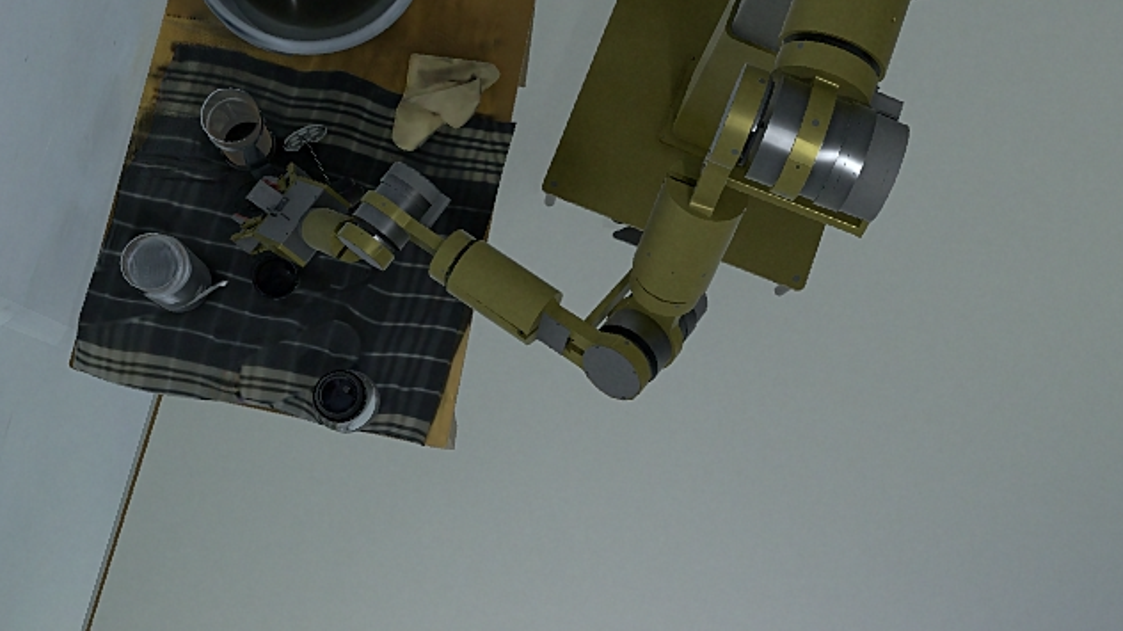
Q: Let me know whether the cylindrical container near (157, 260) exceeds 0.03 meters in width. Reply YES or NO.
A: YES
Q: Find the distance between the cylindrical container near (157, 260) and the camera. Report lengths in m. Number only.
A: 1.60
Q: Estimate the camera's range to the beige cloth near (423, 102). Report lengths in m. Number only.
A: 1.81
